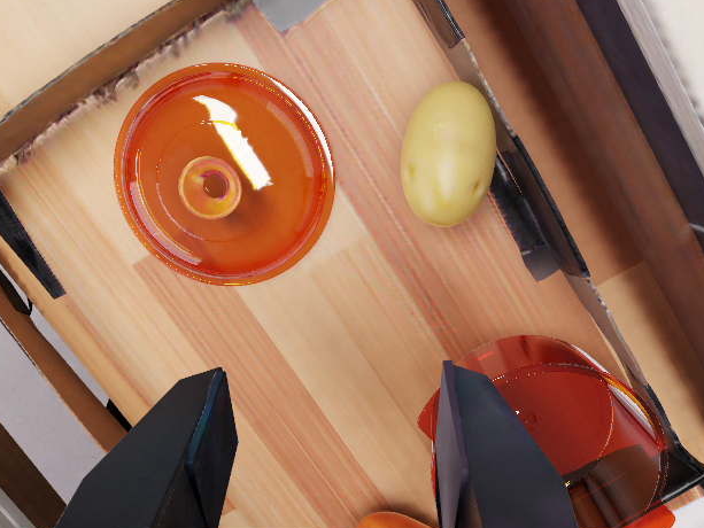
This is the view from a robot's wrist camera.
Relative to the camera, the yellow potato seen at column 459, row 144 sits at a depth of 18.7 cm.
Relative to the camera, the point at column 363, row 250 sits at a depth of 23.1 cm.
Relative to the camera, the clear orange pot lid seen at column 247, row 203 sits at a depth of 21.1 cm.
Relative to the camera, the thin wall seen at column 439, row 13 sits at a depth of 19.0 cm.
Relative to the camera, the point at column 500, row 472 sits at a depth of 9.4 cm.
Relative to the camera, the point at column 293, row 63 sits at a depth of 21.4 cm.
